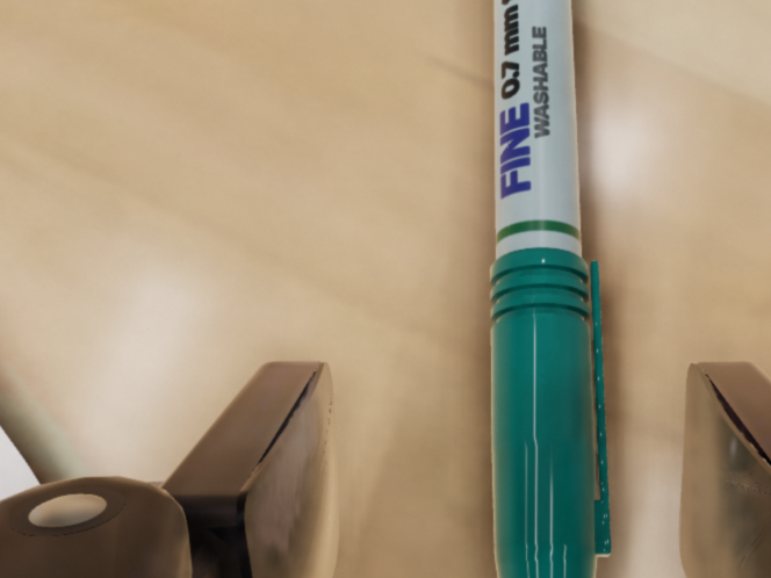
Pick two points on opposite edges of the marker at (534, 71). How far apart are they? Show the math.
Real size ≈ 1.0 cm
Edges: (494, 73), (574, 71)
Size in pixels = √((574 − 494)² + (73 − 71)²) = 80 px
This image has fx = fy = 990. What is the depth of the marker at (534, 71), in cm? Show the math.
Depth = focal length × real size / size in pixels = 990 × 1.0 / 80 = 12.4 cm
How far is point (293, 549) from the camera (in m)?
0.075
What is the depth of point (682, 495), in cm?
10.2
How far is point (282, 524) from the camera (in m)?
0.073
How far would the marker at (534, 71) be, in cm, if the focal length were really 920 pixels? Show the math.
Depth = focal length × real size / size in pixels = 920 × 1.0 / 80 = 11.5 cm
